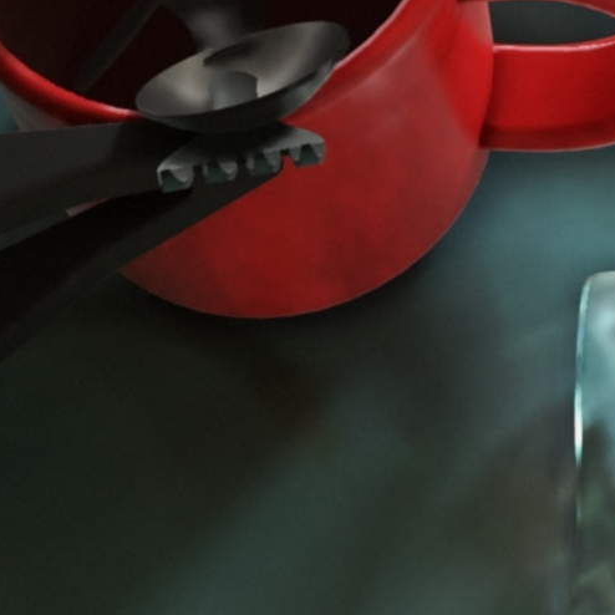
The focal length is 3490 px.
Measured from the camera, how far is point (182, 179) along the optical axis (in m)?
0.48

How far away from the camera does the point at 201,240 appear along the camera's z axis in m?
0.57

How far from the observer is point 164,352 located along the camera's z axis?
612 mm

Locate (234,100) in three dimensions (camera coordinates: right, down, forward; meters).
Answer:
(-0.011, -0.031, 0.518)

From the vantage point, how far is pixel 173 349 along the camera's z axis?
61.2 cm

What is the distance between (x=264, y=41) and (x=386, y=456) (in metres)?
0.09

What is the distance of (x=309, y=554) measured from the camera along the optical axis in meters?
0.59

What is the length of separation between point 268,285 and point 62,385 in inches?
1.86

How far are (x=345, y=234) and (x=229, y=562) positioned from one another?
6.2cm

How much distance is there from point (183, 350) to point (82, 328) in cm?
1.9

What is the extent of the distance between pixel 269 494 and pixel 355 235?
5.1 centimetres

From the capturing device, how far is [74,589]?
0.60m

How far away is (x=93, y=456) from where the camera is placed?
0.61 meters

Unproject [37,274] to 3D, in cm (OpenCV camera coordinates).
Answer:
(-4.2, -0.5, 54.1)

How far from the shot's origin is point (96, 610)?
59.6 cm

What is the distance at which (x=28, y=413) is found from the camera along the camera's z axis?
2.006 feet

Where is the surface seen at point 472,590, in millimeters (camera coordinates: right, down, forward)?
(28, 47, 588)
